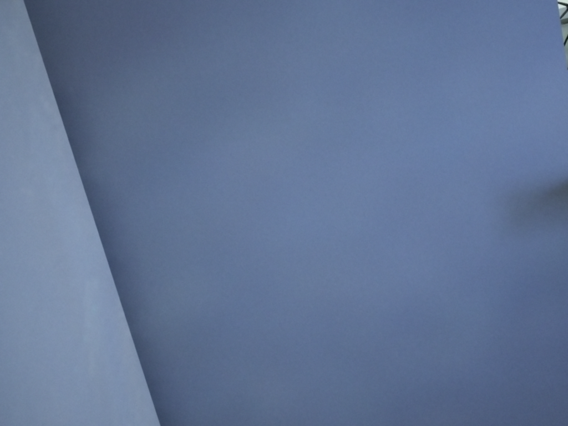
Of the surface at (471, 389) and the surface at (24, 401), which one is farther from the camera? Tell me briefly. I think the surface at (471, 389).
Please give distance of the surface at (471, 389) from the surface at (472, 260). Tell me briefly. My estimate is 0.26m.
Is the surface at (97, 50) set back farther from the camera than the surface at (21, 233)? yes
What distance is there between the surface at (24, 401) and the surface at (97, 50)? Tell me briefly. About 0.72m.
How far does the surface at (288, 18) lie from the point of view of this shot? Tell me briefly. Close to 1.75m.
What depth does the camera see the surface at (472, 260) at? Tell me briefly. Somewhere near 1.91m.
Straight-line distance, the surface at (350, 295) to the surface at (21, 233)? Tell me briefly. Best guess: 0.72m.
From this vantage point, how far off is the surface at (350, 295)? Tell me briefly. It's about 1.92m away.
